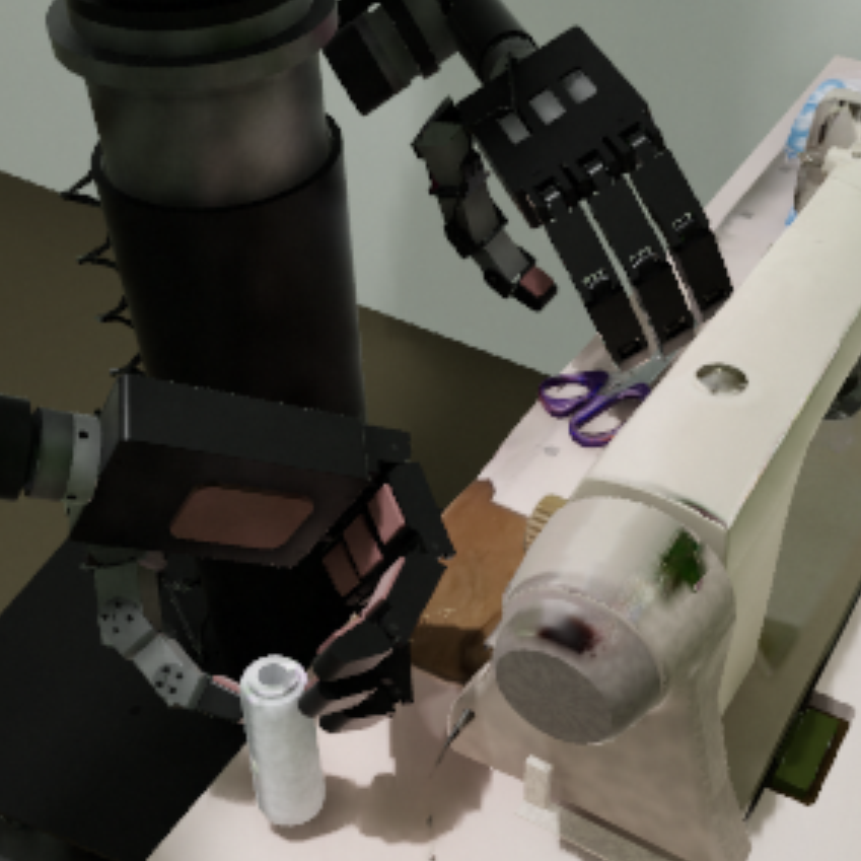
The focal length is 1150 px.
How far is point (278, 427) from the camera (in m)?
0.58
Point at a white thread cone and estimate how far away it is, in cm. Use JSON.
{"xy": [281, 777], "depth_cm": 63.4}
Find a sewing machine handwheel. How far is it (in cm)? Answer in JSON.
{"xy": [570, 667], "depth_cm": 51.9}
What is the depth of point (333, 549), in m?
0.67
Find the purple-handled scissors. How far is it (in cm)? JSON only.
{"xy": [640, 387], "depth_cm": 93.6}
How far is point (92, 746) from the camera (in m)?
1.14
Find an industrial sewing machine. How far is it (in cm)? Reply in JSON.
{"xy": [746, 491], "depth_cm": 56.3}
